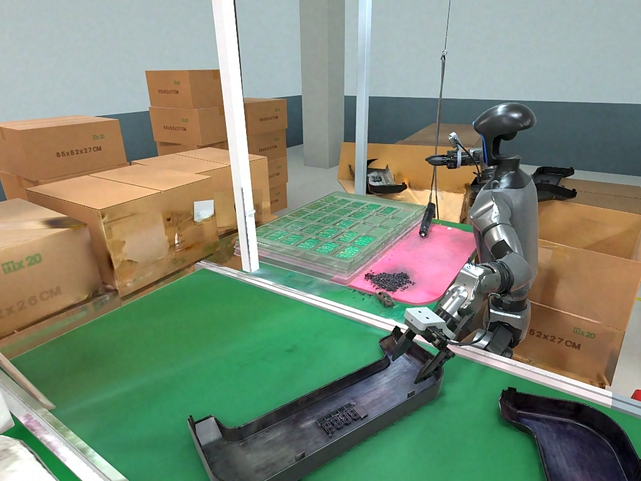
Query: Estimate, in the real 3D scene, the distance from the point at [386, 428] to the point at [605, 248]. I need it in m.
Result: roughly 1.65m
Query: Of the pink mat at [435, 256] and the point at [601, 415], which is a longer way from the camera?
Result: the pink mat at [435, 256]
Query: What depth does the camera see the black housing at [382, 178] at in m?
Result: roughly 2.26m
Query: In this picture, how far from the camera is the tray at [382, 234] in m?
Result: roughly 1.42m
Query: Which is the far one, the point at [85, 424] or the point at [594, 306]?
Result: the point at [594, 306]
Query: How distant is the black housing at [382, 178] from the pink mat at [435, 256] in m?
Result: roughly 0.95m
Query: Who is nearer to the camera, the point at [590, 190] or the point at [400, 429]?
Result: the point at [400, 429]
